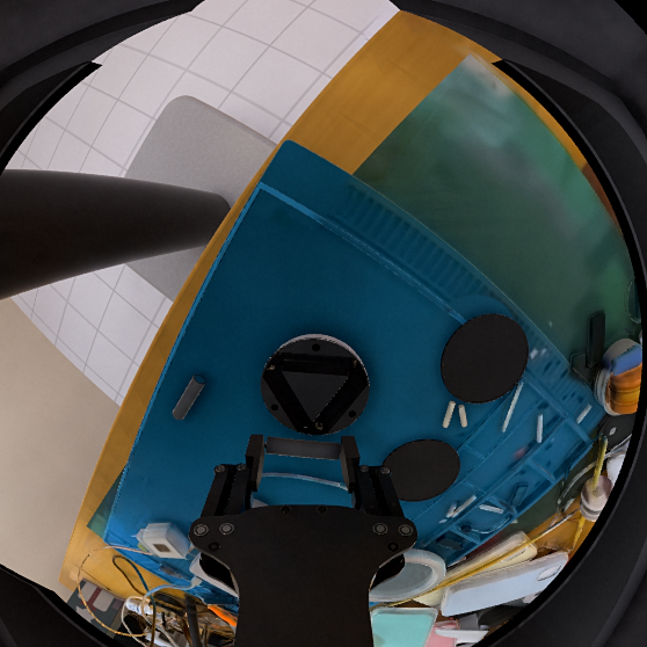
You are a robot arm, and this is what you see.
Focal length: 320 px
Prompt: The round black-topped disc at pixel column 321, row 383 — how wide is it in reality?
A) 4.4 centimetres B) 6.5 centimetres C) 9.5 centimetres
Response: B

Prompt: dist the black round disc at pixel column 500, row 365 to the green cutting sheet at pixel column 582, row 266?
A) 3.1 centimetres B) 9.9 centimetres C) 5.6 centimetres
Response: B

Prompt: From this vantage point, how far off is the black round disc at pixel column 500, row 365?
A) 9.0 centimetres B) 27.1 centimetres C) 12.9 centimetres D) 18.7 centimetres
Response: D

